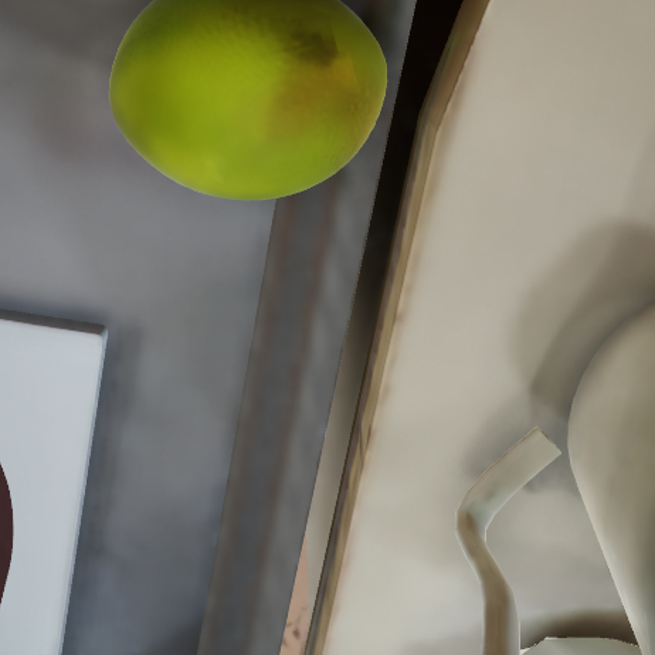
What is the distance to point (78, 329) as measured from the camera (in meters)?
0.326

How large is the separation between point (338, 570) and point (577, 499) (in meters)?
0.086

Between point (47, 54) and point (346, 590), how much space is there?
200 mm

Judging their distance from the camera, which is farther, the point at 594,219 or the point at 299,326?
the point at 299,326

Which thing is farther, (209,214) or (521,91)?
(209,214)

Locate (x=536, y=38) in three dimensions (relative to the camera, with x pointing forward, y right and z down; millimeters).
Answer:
(281, 60, -82)

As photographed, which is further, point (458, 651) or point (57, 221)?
point (458, 651)

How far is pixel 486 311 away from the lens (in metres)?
0.311

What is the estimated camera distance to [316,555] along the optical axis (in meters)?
0.768

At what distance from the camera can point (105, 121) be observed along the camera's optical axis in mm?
310

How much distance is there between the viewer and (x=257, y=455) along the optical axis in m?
0.348

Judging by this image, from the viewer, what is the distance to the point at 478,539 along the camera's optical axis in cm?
29.9

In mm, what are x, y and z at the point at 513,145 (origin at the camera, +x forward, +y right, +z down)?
(292, 55, -54)

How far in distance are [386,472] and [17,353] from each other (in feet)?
0.413

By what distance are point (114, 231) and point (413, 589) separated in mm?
158

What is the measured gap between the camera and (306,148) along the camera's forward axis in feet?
0.824

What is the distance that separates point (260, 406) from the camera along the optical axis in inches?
13.54
